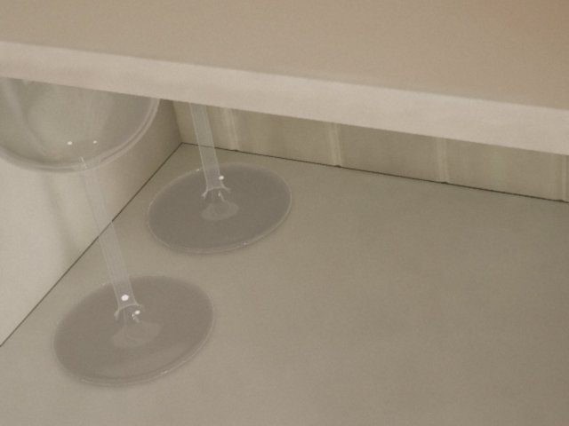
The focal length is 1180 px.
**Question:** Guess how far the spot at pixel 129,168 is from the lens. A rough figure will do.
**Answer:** Approx. 68 cm

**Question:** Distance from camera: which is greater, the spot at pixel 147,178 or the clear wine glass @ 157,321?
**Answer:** The spot at pixel 147,178

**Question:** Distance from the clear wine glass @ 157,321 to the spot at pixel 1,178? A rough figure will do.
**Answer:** Approx. 10 cm

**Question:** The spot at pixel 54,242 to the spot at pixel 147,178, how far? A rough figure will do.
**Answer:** Approx. 9 cm

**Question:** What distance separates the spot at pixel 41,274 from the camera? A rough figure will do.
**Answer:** Approx. 62 cm

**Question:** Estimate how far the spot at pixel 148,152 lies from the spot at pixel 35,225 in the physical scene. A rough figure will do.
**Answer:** Approx. 11 cm

